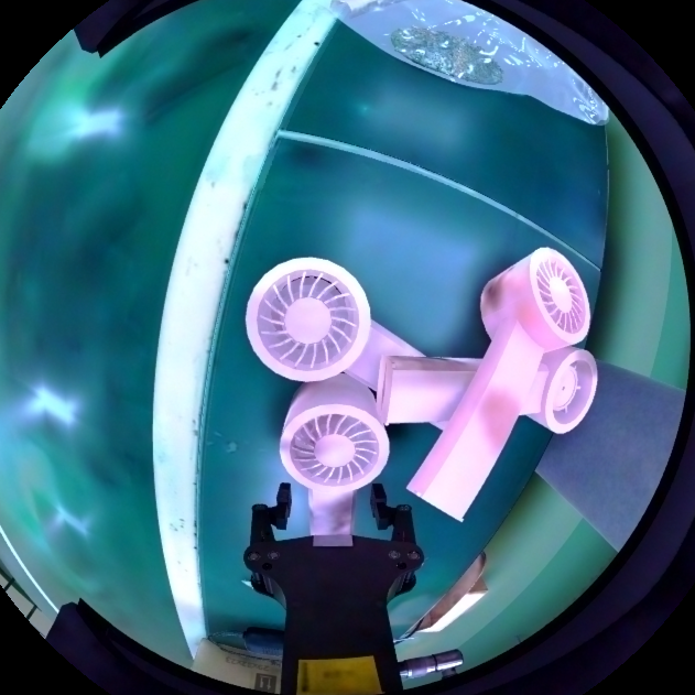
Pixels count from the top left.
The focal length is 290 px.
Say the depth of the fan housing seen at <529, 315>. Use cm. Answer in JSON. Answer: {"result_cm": 13.5}
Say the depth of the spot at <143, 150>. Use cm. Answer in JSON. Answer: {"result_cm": 15.0}
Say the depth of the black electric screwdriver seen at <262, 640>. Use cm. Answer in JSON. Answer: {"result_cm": 23.1}
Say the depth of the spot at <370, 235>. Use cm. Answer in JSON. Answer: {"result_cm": 17.5}
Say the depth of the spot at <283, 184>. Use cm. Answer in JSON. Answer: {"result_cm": 16.5}
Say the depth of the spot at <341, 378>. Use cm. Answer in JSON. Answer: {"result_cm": 18.0}
